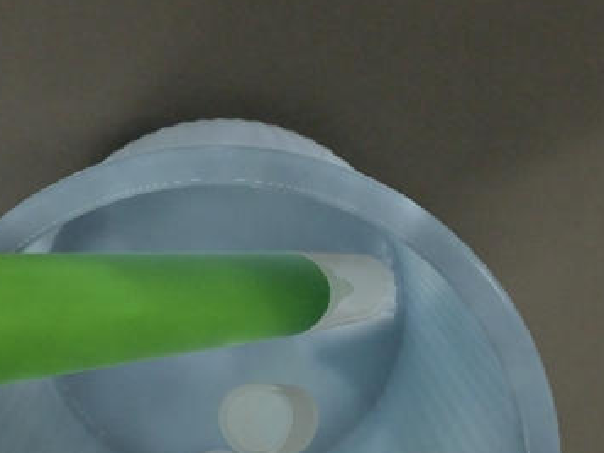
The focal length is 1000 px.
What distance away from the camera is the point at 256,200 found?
0.216 metres

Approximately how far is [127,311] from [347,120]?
0.346 ft

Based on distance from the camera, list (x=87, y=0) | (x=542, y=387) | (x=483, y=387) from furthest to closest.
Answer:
1. (x=87, y=0)
2. (x=483, y=387)
3. (x=542, y=387)

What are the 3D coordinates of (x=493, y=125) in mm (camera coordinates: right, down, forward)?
(42, -22, 223)

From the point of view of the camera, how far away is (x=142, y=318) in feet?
0.425

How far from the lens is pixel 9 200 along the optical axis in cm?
21.9

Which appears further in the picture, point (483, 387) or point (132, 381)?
point (132, 381)

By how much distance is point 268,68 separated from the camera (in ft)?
0.714

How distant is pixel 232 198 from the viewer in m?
0.215

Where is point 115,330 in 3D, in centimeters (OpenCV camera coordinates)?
(-2.3, 1.3, 12.5)

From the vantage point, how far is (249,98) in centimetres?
21.8

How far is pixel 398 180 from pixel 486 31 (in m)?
0.037

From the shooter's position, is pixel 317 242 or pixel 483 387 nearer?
pixel 483 387

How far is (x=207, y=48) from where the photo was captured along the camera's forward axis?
0.216 metres

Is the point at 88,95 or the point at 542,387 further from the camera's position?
the point at 88,95

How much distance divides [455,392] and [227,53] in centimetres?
8.9

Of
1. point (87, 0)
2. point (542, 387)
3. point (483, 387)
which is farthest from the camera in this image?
point (87, 0)

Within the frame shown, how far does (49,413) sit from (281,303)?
0.221 ft

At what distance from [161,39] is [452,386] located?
9.6 cm

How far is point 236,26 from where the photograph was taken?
21.5 cm

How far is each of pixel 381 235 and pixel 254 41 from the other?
5.0cm

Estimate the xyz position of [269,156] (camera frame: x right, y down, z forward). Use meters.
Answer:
(-0.004, -0.009, 0.126)

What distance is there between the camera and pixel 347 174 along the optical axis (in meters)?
0.127
